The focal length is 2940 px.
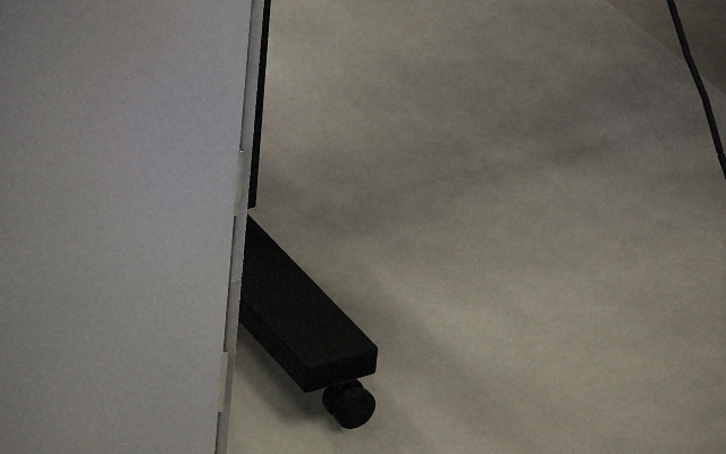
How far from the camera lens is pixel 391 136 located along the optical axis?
2793 millimetres

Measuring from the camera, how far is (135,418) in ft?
6.452

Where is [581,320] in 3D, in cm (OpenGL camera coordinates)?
(19.1, -8.2, -256.2)

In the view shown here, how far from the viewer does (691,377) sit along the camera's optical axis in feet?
8.218

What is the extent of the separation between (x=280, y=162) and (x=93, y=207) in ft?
2.929

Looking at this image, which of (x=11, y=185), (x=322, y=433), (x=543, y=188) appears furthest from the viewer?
(x=543, y=188)

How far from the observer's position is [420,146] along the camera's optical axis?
2.782 metres

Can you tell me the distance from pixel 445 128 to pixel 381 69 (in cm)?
12.0

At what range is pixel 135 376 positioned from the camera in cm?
194.6

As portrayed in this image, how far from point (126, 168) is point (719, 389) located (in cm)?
80.7

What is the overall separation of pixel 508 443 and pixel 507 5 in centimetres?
75.2

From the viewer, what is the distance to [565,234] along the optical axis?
2.677 meters

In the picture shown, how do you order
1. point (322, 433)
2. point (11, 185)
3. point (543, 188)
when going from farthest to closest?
point (543, 188) > point (322, 433) > point (11, 185)

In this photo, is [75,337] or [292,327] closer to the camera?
[75,337]

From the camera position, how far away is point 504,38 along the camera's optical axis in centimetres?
297.6

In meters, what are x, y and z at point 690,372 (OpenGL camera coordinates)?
(0.280, -0.125, -2.510)

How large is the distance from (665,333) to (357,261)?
0.917 feet

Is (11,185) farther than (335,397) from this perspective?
No

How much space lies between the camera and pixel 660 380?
249.7 centimetres

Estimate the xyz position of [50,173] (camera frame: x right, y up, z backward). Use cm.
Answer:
(-19.3, 3.3, -181.6)

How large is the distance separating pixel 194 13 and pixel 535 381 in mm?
761

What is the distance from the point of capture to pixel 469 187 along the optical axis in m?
2.729
